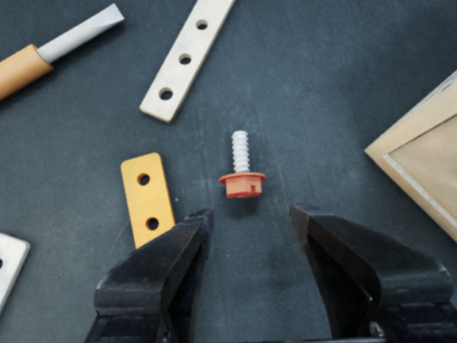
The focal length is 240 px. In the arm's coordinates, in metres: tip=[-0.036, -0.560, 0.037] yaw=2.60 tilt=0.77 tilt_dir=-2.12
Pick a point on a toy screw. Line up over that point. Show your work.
Toy screw: at (246, 187)
Where the gripper would land: (248, 216)
Offset right in the picture ≈ -0.001 m
Offset up in the picture ≈ 0.016 m
Picture right, in the arm's axes = (cos(yaw), sin(yaw)) = (cos(2.60), sin(2.60)) = (-0.857, 0.516)
Picture up, in the arm's axes = (-sin(yaw), cos(yaw)) = (-0.516, -0.857)
Move = offset right × picture right + offset up × picture up = -0.001 × (-0.857, 0.516) + 0.016 × (-0.516, -0.857) = (-0.007, -0.014) m
Target = tip + move = (-0.036, -0.560) + (-0.007, -0.014) = (-0.043, -0.574) m
Length of the move = √((-0.007)² + (-0.014)²) = 0.016 m
Lined up already (within 0.02 m)? 0.016 < 0.02, so yes
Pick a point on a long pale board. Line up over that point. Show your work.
Long pale board: at (193, 40)
Where the gripper would land: (248, 216)
Offset right in the picture ≈ -0.038 m
Offset up in the picture ≈ 0.152 m
Picture right, in the arm's axes = (cos(yaw), sin(yaw)) = (cos(2.60), sin(2.60)) = (-0.857, 0.516)
Picture up, in the arm's axes = (-sin(yaw), cos(yaw)) = (-0.516, -0.857)
Move = offset right × picture right + offset up × picture up = -0.038 × (-0.857, 0.516) + 0.152 × (-0.516, -0.857) = (-0.046, -0.150) m
Target = tip + move = (-0.036, -0.560) + (-0.046, -0.150) = (-0.082, -0.710) m
Length of the move = √((-0.046)² + (-0.150)²) = 0.157 m
Lined up already (within 0.02 m)? 0.157 ≥ 0.02, so no
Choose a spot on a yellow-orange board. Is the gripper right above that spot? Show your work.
Yellow-orange board: at (147, 199)
Where the gripper would land: (248, 216)
Offset right in the picture ≈ -0.076 m
Offset up in the picture ≈ 0.016 m
Picture right, in the arm's axes = (cos(yaw), sin(yaw)) = (cos(2.60), sin(2.60)) = (-0.857, 0.516)
Picture up, in the arm's axes = (-sin(yaw), cos(yaw)) = (-0.516, -0.857)
Move = offset right × picture right + offset up × picture up = -0.076 × (-0.857, 0.516) + 0.016 × (-0.516, -0.857) = (0.057, -0.053) m
Target = tip + move = (-0.036, -0.560) + (0.057, -0.053) = (0.021, -0.613) m
Length of the move = √(0.057² + (-0.053)²) = 0.078 m
Lined up (within 0.02 m)? 0.078 ≥ 0.02, so no
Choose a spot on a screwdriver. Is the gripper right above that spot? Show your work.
Screwdriver: at (29, 63)
Where the gripper would land: (248, 216)
Offset right in the picture ≈ -0.169 m
Offset up in the picture ≈ 0.130 m
Picture right, in the arm's axes = (cos(yaw), sin(yaw)) = (cos(2.60), sin(2.60)) = (-0.857, 0.516)
Picture up, in the arm's axes = (-sin(yaw), cos(yaw)) = (-0.516, -0.857)
Move = offset right × picture right + offset up × picture up = -0.169 × (-0.857, 0.516) + 0.130 × (-0.516, -0.857) = (0.078, -0.199) m
Target = tip + move = (-0.036, -0.560) + (0.078, -0.199) = (0.042, -0.759) m
Length of the move = √(0.078² + (-0.199)²) = 0.214 m
Lined up (within 0.02 m)? 0.214 ≥ 0.02, so no
